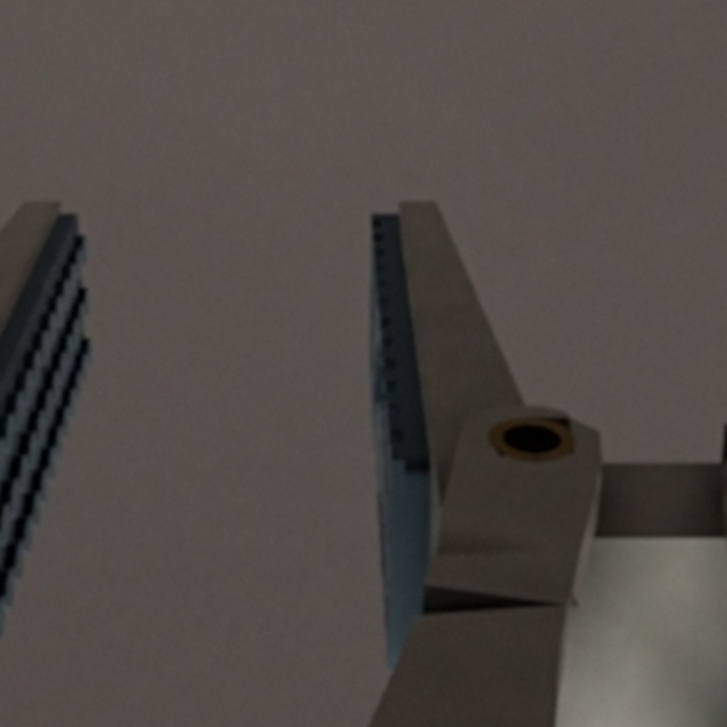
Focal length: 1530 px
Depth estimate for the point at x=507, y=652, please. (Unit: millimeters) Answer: 85 mm
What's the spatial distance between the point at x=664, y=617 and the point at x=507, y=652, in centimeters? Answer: 2.5 cm
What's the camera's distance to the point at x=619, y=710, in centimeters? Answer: 11.0 cm
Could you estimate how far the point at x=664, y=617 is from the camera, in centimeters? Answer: 10.6 cm
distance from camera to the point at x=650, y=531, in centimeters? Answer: 10.4 cm
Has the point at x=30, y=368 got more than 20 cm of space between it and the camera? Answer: No
